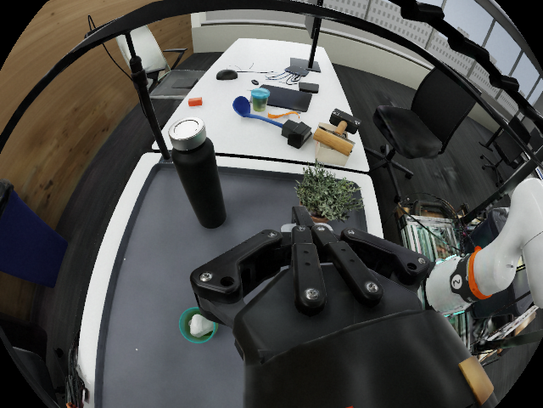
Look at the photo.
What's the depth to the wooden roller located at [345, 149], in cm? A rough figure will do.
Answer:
56 cm
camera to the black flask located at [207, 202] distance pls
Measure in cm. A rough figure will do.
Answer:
39 cm
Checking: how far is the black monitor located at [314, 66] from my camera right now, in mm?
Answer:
1094 mm
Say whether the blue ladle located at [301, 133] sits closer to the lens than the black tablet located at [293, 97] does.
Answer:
yes
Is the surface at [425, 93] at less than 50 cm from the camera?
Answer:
no
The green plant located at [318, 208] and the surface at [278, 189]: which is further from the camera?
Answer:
the surface at [278, 189]
